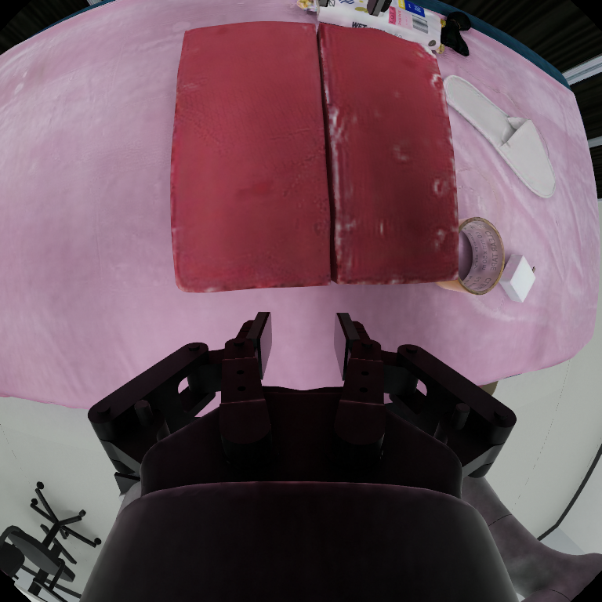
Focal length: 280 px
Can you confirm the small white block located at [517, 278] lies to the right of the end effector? Yes.
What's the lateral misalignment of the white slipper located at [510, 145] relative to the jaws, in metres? Estimate: 0.317m to the right.
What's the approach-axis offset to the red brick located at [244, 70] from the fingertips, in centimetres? It's 7.0cm.
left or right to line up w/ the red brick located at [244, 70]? Left, judging by the image.
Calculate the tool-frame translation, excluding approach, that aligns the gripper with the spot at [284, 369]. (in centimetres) It's 2.2cm to the left and 11.1cm down.
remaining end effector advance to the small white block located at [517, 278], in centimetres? 16.8cm or so.
